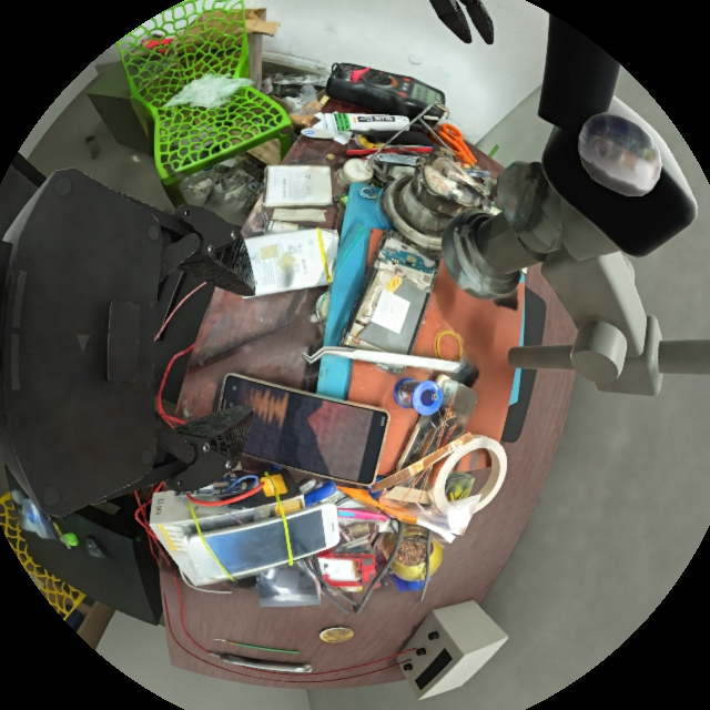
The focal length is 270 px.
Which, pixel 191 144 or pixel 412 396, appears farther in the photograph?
pixel 191 144

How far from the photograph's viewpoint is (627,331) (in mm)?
124

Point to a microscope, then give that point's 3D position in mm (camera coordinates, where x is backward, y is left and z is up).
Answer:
[578, 230], at (-103, -124, 70)

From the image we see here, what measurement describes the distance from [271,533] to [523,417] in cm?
36.3

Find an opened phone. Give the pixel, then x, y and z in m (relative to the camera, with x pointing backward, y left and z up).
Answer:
[383,313], at (-0.264, -0.028, 0.041)

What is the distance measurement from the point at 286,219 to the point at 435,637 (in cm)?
68.4

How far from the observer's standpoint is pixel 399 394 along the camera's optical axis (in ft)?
0.852

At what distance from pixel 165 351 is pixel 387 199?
0.739 meters

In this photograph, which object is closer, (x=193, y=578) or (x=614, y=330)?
(x=614, y=330)

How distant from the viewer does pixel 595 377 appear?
14.6cm

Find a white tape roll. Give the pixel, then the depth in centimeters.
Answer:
(495, 485), 27.8 centimeters

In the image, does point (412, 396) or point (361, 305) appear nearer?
point (412, 396)

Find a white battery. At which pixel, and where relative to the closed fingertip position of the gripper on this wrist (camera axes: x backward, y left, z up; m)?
[316,189], offset (-0.088, -0.029, 0.197)

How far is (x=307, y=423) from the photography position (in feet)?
0.822

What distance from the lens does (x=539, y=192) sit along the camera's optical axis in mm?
108

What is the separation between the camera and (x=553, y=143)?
0.061 m

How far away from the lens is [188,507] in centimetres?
17.6

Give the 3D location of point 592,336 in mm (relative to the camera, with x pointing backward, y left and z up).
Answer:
(-133, -160, 12)

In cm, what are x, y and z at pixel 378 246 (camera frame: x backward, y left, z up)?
(-26.3, -2.5, 11.1)

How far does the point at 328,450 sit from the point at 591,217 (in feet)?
0.849

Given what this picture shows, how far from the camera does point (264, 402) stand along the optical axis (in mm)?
253
